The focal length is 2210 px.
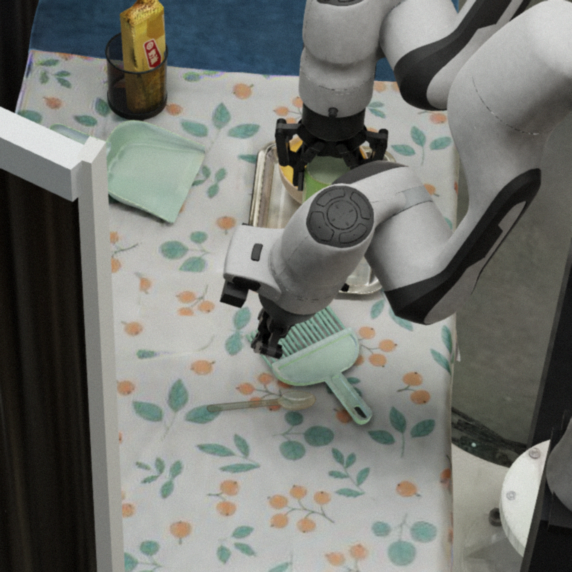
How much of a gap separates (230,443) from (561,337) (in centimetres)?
66.9

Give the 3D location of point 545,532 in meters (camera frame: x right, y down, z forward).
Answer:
(0.306, 0.291, 2.605)

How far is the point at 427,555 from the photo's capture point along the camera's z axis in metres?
2.54

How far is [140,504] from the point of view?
2.57 meters

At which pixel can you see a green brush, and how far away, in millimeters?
(342, 346), 2728 millimeters

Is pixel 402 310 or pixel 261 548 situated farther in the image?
pixel 261 548

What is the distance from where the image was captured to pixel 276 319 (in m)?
2.48

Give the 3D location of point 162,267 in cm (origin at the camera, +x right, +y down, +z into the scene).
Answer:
(-15.7, -2.3, 280.6)

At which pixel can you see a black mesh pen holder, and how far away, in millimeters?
(122, 98), 2942 millimeters

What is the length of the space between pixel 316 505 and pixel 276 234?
0.35 m

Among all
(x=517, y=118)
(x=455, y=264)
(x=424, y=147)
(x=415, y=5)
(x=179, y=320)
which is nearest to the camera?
(x=517, y=118)

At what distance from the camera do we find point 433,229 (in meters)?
2.36

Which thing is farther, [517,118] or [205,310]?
[205,310]

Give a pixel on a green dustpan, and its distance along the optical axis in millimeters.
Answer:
(135, 165), 2912 millimeters

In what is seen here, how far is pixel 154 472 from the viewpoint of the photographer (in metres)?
2.60

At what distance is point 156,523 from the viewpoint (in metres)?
2.56

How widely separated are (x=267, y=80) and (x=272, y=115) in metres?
0.06

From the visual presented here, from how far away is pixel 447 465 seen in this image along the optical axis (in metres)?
2.63

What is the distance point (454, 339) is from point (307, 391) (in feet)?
0.68

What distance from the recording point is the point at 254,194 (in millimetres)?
2870
